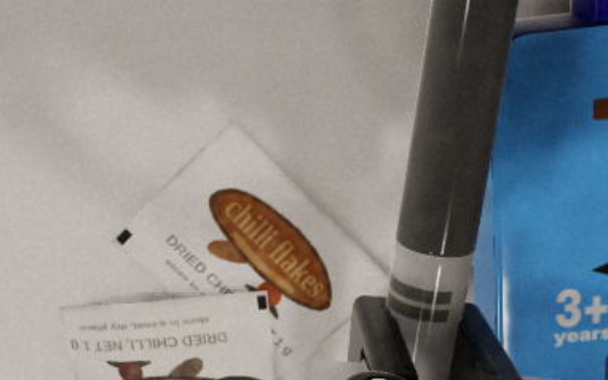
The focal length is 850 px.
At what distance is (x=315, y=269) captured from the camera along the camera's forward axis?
23.1 cm

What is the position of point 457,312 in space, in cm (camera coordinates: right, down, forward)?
(2.8, 2.2, 15.5)

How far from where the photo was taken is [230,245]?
0.227 m

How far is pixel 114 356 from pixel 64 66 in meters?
0.081

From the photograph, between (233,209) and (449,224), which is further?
(233,209)

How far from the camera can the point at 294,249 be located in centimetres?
22.9

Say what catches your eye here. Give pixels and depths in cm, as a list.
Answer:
- pepper packet (227, 249): 22.8 cm

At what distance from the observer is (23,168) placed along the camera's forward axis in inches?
8.66

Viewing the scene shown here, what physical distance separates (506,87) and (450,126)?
7.2cm

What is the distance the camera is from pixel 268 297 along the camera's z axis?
9.16 inches

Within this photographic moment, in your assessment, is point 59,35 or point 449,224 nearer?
point 449,224

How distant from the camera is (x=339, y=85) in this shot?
222 millimetres

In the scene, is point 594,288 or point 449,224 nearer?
point 449,224

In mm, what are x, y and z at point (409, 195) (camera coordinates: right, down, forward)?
(18, 1, 151)

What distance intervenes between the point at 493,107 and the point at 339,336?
11.3cm

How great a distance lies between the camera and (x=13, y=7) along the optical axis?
209mm

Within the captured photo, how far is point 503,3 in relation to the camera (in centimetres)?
13.8

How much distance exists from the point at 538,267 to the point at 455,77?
3.78 inches
